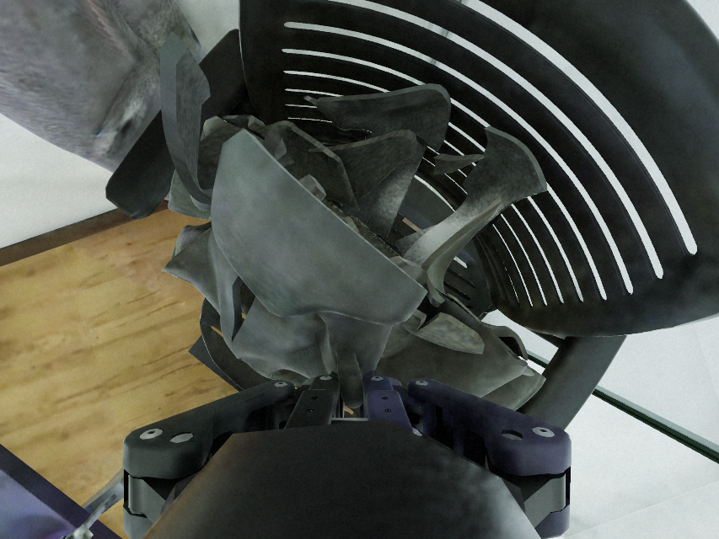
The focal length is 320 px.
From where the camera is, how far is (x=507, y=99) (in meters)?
0.27

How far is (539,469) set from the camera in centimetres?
8.5

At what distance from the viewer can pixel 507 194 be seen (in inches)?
10.60

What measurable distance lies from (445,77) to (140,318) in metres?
1.17

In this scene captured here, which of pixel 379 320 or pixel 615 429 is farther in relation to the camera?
pixel 615 429

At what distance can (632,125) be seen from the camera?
225 mm

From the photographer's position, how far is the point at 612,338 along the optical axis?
0.37 meters

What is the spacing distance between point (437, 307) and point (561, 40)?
0.667ft

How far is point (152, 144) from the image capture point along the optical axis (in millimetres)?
339

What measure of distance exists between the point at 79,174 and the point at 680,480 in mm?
2024

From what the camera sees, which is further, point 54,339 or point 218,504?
point 54,339

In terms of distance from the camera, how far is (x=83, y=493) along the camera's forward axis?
1.07 meters

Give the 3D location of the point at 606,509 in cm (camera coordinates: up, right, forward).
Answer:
(-83.8, 86.2, 110.7)

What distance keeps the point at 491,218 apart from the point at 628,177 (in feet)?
0.33

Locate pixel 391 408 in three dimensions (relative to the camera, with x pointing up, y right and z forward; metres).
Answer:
(-0.044, 0.010, 0.099)

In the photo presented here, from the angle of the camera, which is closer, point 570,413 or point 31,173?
point 570,413

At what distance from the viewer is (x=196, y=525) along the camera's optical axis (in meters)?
0.03
